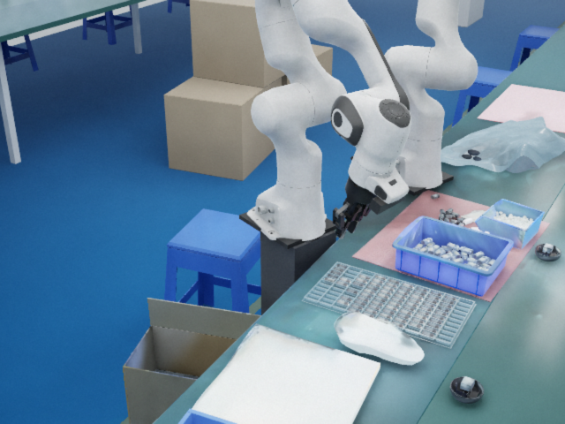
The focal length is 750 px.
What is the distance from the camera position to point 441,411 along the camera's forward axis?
4.454 ft

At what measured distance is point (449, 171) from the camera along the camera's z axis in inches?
89.10

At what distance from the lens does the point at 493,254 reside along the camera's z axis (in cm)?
179.1

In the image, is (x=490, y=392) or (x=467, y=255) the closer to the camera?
(x=490, y=392)

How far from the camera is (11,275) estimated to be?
311.9 centimetres

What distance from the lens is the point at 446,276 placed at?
1701 mm

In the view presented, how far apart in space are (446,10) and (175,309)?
106.8 cm

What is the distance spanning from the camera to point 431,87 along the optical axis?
202.9 cm

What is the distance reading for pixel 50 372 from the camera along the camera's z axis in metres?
2.579

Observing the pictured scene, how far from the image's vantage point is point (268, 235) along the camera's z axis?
1894 mm

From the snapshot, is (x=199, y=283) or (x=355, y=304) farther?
(x=199, y=283)

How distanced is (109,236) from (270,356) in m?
2.108

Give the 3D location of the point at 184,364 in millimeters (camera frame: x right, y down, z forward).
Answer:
(-273, 422, 2075)

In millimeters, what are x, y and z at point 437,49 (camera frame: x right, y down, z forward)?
(411, -432, 1994)

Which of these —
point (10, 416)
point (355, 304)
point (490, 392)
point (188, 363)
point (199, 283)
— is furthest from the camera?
point (199, 283)

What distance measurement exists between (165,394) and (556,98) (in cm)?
186.4

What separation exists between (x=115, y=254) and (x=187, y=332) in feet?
4.407
